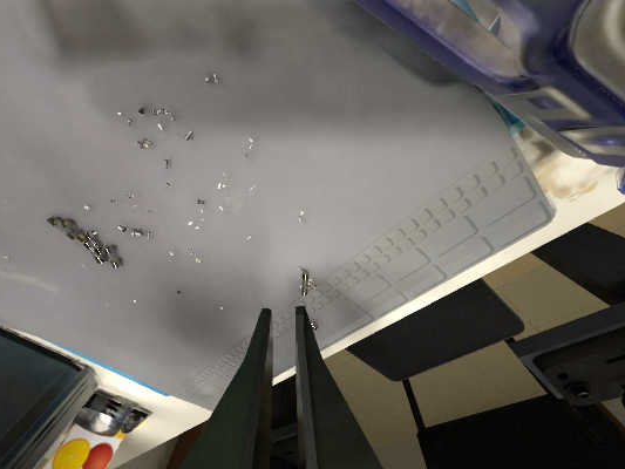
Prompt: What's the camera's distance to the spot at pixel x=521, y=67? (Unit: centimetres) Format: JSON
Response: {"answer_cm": 7.7}

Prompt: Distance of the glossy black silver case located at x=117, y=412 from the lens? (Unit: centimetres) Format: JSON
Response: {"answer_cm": 27.9}

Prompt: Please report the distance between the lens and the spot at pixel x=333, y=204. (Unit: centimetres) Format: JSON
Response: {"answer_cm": 14.0}

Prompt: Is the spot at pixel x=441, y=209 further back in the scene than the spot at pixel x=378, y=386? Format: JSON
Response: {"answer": false}

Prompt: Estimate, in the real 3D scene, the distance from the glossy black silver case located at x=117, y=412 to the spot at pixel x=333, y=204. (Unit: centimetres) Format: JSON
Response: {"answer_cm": 41.8}

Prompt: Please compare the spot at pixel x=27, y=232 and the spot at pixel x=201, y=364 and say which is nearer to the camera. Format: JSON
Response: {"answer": "spot at pixel x=27, y=232"}

